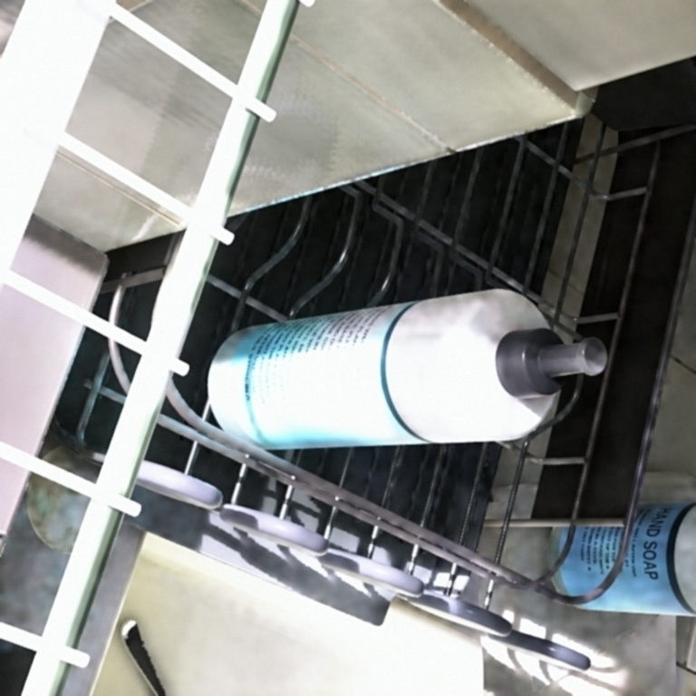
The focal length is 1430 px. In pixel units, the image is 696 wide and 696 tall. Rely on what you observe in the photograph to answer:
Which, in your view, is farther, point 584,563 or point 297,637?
point 297,637

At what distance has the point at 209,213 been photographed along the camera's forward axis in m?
0.255

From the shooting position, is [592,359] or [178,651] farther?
[178,651]

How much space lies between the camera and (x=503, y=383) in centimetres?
56.0

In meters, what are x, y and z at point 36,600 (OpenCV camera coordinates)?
(-0.147, 0.119, 0.678)

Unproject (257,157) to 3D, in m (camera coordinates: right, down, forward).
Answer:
(-0.031, -0.065, 0.490)

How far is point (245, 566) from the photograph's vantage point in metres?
0.721

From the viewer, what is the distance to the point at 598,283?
34.43 inches

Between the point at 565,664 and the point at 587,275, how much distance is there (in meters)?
0.317

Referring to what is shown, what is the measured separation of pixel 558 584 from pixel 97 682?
30.1 centimetres

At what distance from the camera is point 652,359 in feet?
2.676

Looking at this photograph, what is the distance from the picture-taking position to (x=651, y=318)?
829 mm

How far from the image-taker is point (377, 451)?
805 millimetres

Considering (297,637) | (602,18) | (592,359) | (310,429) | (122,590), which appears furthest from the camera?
(297,637)

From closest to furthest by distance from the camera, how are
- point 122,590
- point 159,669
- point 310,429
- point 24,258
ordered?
1. point 24,258
2. point 310,429
3. point 122,590
4. point 159,669

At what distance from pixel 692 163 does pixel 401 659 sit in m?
0.428

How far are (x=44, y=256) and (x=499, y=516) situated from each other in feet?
1.253

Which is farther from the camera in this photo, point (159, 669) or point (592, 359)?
point (159, 669)

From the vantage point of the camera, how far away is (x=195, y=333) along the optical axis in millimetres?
735

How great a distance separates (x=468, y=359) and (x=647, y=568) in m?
0.334

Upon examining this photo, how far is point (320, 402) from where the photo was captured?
2.037 feet

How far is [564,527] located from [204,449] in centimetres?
27.1

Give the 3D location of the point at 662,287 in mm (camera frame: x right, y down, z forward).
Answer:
(183, -35, 832)
